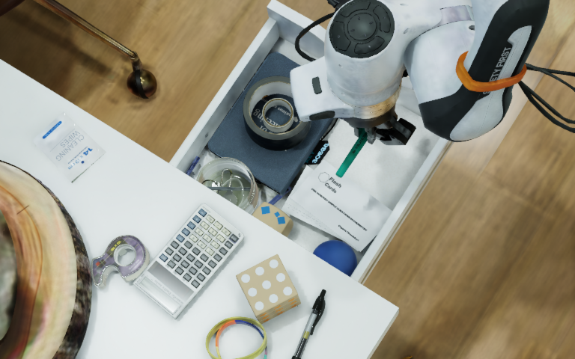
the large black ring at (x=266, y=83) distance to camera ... 1.87 m
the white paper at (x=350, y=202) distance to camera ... 1.86 m
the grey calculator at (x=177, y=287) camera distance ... 1.61 m
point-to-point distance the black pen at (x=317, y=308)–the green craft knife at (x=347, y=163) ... 0.23 m
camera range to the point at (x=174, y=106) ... 2.48 m
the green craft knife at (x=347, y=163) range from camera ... 1.73 m
